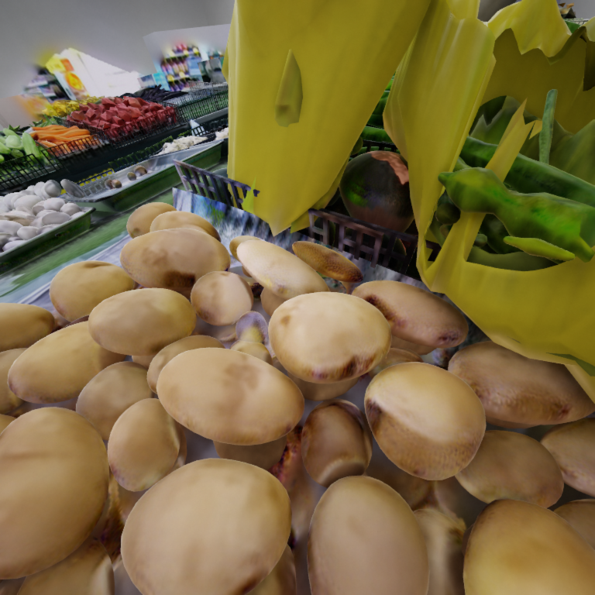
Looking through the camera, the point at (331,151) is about 234mm away.
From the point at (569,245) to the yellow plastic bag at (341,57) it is 207mm.
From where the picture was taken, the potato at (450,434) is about 143mm away.
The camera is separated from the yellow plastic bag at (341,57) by 190mm.
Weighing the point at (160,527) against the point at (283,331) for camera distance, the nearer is the point at (160,527).
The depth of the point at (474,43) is 167mm.
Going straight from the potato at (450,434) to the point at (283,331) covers 124mm.
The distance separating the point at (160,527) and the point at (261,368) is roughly 95mm.
